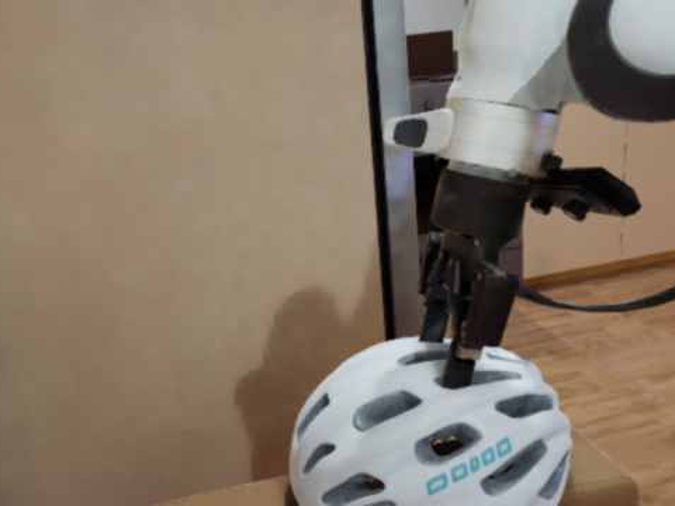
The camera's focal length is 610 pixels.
- far object the point at (x=300, y=419) vs the point at (x=446, y=125): The point at (x=300, y=419).
- range to the point at (x=456, y=308): 49 cm.
- camera-nearest of the point at (x=598, y=92) and the point at (x=339, y=464): The point at (x=598, y=92).
- camera range to the point at (x=560, y=464): 51 cm.
- distance from camera to the point at (x=490, y=470): 46 cm.
